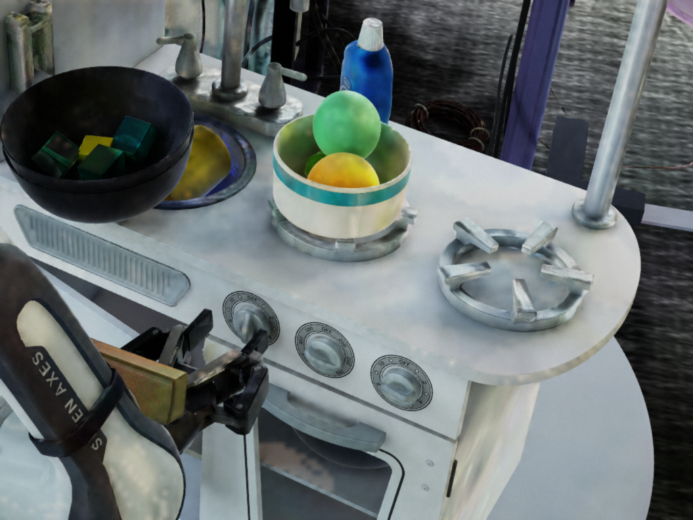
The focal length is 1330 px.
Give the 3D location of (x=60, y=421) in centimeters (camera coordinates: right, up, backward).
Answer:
(-17.1, -9.7, -79.7)

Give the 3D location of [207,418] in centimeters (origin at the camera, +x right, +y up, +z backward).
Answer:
(-11.3, -12.9, -107.7)

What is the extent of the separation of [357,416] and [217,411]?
16.0cm

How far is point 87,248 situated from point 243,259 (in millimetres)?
164

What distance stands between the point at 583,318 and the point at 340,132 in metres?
0.266

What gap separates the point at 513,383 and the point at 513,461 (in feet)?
1.395

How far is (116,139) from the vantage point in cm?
122.7

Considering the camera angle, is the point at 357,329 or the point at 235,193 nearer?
the point at 357,329

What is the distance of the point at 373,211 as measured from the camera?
45.29 inches

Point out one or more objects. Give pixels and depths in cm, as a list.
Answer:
- green toy fruit (341, 112): 115.8 cm
- green block (130, 133): 122.7 cm
- black bowl (101, 210): 114.7 cm

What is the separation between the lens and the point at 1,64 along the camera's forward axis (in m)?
1.202

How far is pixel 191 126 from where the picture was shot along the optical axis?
1.174 metres

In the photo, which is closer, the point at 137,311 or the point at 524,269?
the point at 524,269

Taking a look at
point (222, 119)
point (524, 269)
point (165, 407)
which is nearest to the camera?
point (165, 407)

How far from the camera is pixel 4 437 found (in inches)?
34.60

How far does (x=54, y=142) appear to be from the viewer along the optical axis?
1.205 metres

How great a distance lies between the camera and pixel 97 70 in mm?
1240

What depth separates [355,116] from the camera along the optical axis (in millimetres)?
1157
